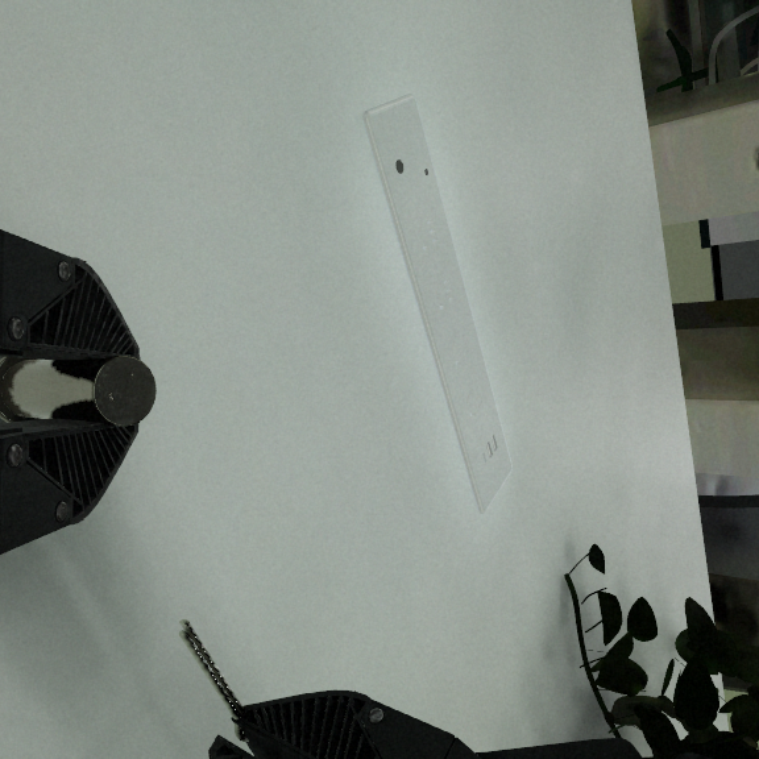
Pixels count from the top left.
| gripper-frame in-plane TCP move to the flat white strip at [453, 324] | 13.4 centimeters to the right, 4.3 centimeters up |
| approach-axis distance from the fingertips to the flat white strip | 24.5 centimeters |
